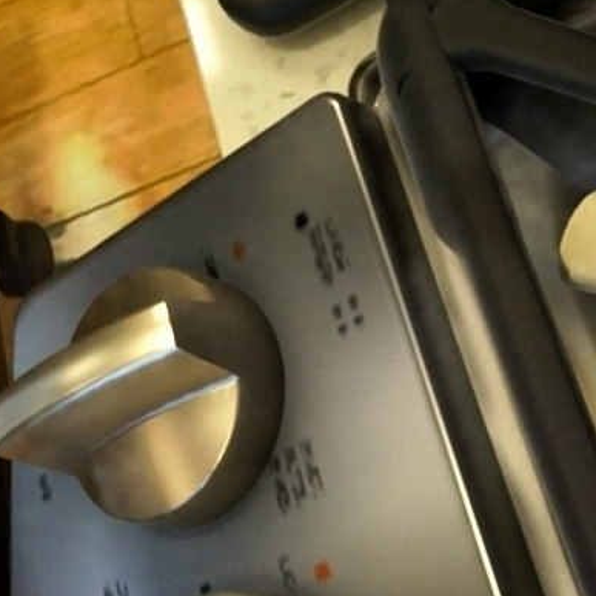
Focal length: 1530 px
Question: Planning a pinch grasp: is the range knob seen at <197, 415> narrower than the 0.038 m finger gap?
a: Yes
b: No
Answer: b

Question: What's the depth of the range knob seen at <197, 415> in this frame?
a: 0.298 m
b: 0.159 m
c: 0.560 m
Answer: a

